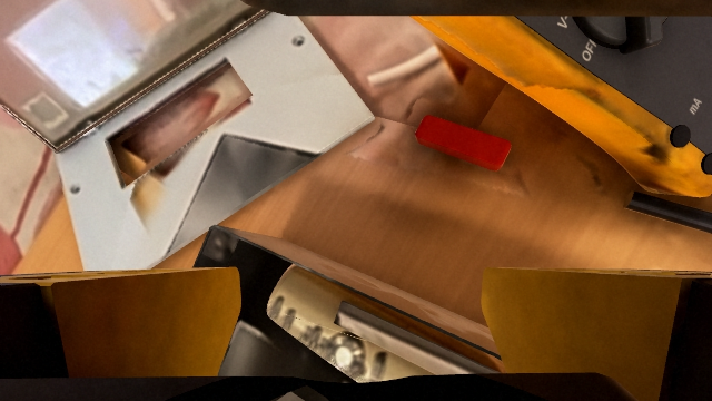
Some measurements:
> camera to the small red block near (x=482, y=154) longer than camera to point (x=444, y=370)?
(a) Yes (b) No
a
> Give an estimate of the distance between the small red block near (x=482, y=154) and point (x=160, y=284).
(a) 8.1 cm (b) 32.9 cm (c) 66.1 cm (d) 16.3 cm
d
> Compute the depth of point (x=75, y=346) in camera coordinates.
(a) 1.3 cm (b) 0.7 cm (c) 3.9 cm (d) 2.2 cm
c
> What's the camera's distance to point (x=47, y=18)?
(a) 54.9 cm (b) 24.8 cm (c) 36.9 cm
b
> ok so point (x=60, y=43) and point (x=160, y=284), which one is further away from the camera in this shot
(a) point (x=160, y=284) (b) point (x=60, y=43)
b
> How far does the camera sit from point (x=639, y=145)?
(a) 12.3 cm (b) 2.6 cm (c) 7.3 cm (d) 4.4 cm
a
